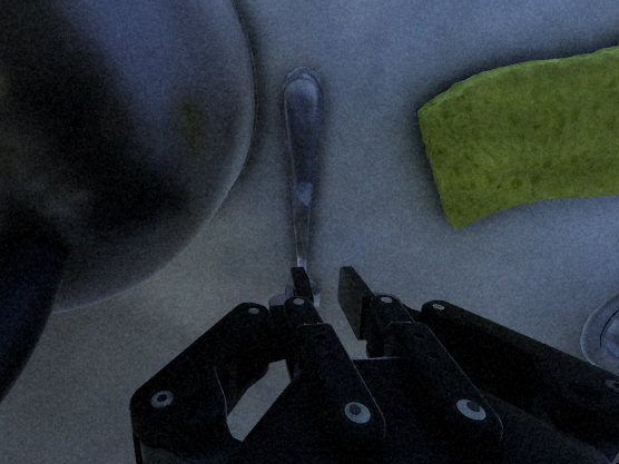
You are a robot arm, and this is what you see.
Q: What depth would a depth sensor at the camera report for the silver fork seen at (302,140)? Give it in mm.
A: 179
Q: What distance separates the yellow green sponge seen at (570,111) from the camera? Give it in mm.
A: 157
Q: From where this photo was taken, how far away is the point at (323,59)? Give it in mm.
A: 164
